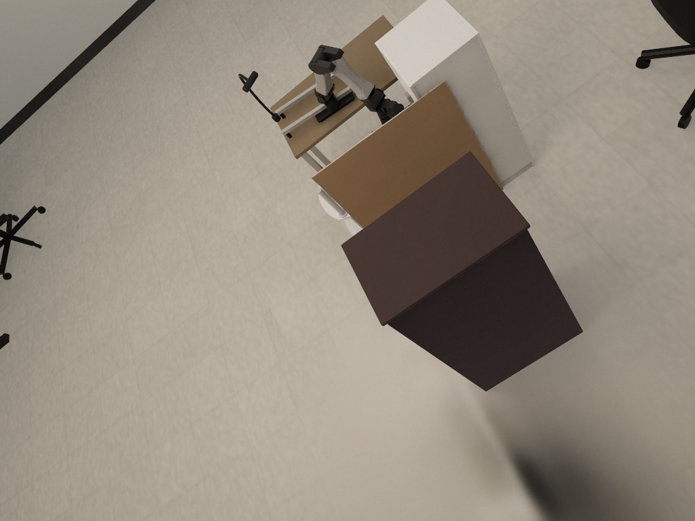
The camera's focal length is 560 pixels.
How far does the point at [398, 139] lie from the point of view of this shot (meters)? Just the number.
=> 2.12
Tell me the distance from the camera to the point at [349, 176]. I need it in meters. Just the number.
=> 2.17
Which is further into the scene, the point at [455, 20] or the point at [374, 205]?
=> point at [374, 205]
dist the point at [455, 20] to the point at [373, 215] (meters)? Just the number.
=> 0.83
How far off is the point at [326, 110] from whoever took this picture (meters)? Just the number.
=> 2.51
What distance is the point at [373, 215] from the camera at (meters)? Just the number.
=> 2.40
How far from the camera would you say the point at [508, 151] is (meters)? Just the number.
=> 2.43
